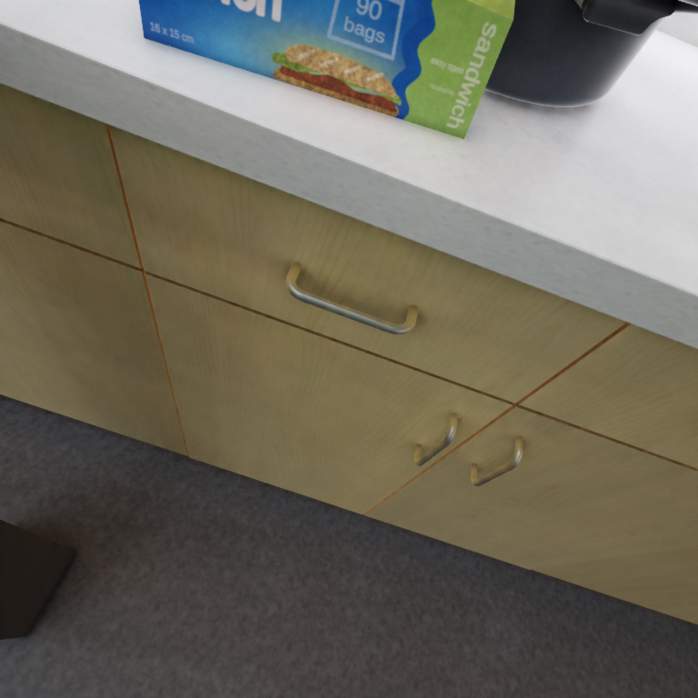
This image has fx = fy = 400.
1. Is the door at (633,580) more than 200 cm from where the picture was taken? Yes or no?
No.
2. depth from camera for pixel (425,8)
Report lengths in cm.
Estimated at 20.6 cm.
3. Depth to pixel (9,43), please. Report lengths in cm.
Depth: 20.4 cm.
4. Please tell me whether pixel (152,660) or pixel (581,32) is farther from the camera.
Pixel (152,660) is more distant.
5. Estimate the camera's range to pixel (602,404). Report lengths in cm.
Looks like 36.4 cm.
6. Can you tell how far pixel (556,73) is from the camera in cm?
Somewhere near 28.2 cm.
